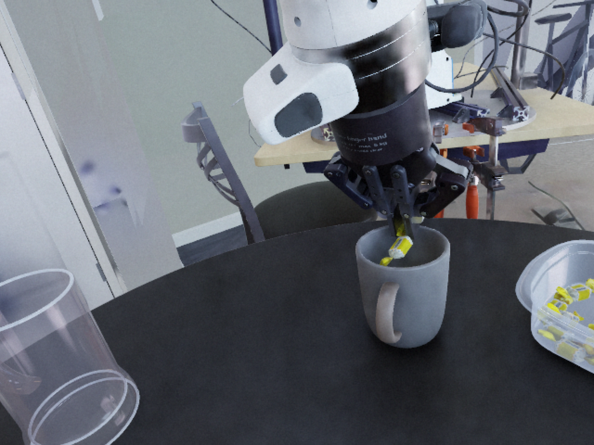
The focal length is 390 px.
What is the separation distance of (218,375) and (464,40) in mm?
378

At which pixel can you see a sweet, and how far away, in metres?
[403,247], 0.376 metres

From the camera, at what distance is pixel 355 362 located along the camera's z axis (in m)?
0.394

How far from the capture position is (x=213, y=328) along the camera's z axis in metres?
0.477

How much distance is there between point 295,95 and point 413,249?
250 millimetres

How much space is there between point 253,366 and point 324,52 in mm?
318

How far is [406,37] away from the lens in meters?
0.219

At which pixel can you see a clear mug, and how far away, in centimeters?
(53, 390), 31.5 centimeters

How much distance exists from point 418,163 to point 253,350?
269mm

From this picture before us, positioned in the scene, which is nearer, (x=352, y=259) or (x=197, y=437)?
(x=197, y=437)

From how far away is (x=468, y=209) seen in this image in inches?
30.51

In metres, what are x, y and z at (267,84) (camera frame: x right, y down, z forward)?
(-0.019, -0.091, 0.258)

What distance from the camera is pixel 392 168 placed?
0.315 meters

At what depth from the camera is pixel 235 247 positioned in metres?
2.298

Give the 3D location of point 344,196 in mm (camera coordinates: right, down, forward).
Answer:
(186, -103, 1505)

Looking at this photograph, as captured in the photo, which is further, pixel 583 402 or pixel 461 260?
pixel 461 260

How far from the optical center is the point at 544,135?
689 millimetres

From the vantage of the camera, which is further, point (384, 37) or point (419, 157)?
point (419, 157)

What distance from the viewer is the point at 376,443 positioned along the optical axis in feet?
1.030
